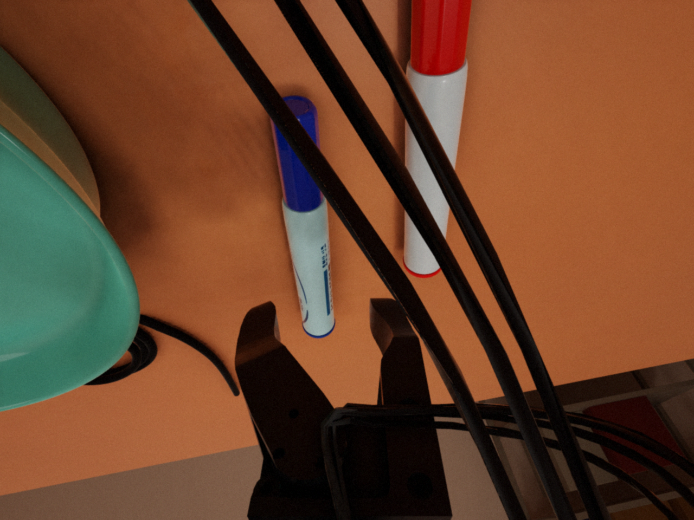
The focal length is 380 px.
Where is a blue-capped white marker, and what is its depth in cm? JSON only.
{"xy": [307, 227], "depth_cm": 14.0}
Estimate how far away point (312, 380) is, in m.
0.088
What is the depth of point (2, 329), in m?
0.142
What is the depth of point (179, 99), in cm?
11.2
